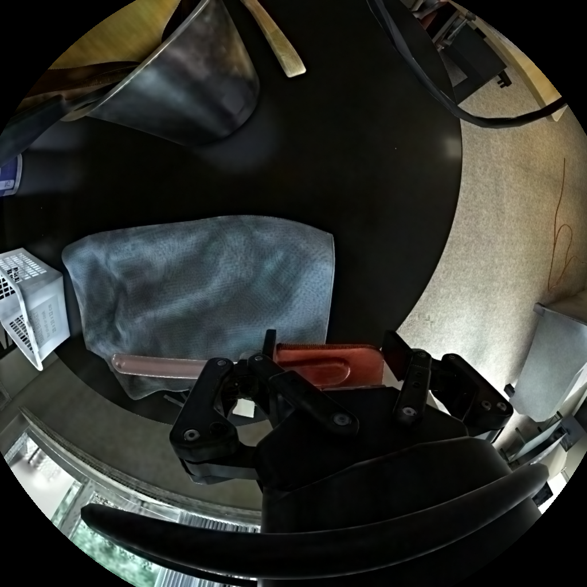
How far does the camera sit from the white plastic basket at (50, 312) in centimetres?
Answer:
25.9
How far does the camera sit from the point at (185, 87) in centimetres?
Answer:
9.5
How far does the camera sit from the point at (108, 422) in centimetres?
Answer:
65.5
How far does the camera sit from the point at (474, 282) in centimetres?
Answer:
97.6
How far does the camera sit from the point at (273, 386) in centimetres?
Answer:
9.1
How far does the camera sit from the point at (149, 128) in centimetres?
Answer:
12.7
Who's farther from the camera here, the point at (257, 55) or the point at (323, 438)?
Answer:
point at (257, 55)
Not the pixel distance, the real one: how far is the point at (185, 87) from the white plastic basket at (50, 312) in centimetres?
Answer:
45.7
